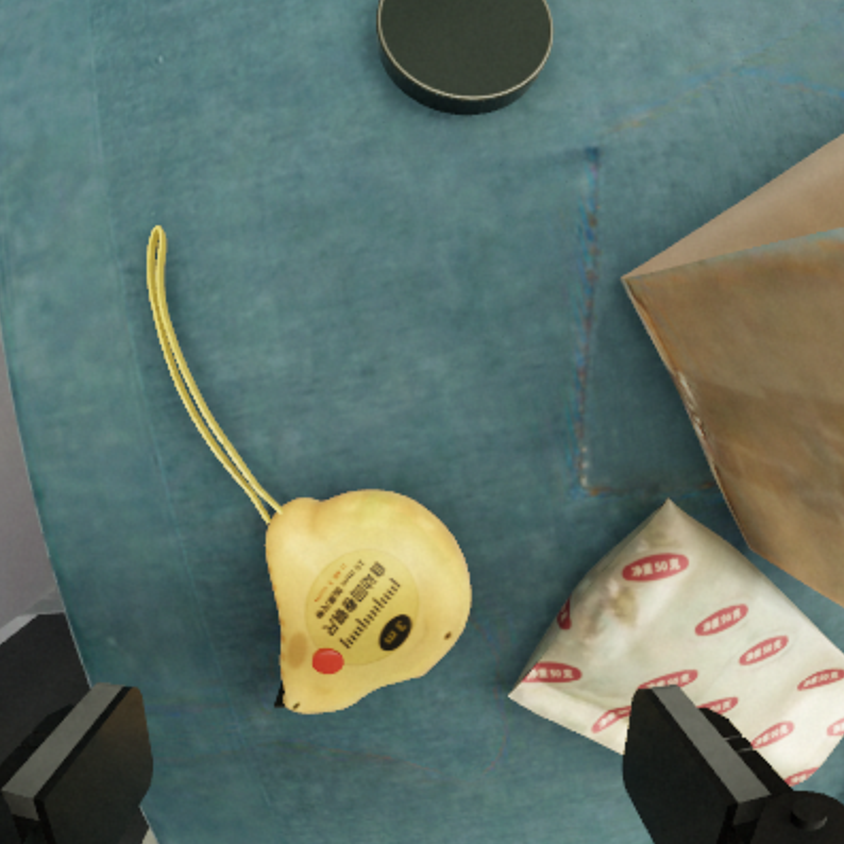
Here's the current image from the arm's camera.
Which way is the spot at pixel column 687, row 668 from the gripper, left or right?
(a) left (b) right
(b) right
Which way is the spot at pixel column 422, row 37 from the gripper, left or right?
(a) left (b) right
(b) right
Say whether the yellow tape measure at column 394, row 611 is less than 200 mm from the pincer tips.
(a) Yes (b) No
(a) Yes
